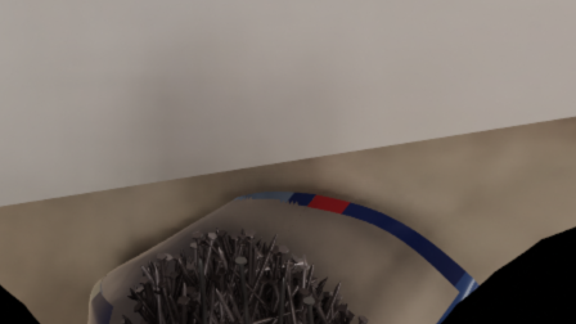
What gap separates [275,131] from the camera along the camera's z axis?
0.115m

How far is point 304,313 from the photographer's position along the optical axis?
175 mm

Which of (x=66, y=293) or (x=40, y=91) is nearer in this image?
(x=40, y=91)

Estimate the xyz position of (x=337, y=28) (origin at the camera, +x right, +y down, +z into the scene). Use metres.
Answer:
(0.010, -0.027, 0.107)

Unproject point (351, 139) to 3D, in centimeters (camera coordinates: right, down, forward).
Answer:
(1.4, -0.5, 11.9)

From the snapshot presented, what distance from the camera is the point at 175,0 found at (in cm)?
9.8

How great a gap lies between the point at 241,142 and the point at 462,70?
0.050 meters

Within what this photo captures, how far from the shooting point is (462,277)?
159 millimetres

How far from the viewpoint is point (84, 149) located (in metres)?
0.109

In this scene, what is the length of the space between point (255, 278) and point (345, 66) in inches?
3.45

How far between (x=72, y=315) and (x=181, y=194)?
68 mm

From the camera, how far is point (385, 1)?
0.106 m

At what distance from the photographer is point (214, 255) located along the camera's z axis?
0.170 m

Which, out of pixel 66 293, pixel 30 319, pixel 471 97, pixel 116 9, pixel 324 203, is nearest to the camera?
pixel 30 319

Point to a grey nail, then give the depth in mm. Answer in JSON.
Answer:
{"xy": [205, 322], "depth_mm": 170}

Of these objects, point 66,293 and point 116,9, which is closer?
point 116,9

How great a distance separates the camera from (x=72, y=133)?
10.6 centimetres

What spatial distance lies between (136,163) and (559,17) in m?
0.096
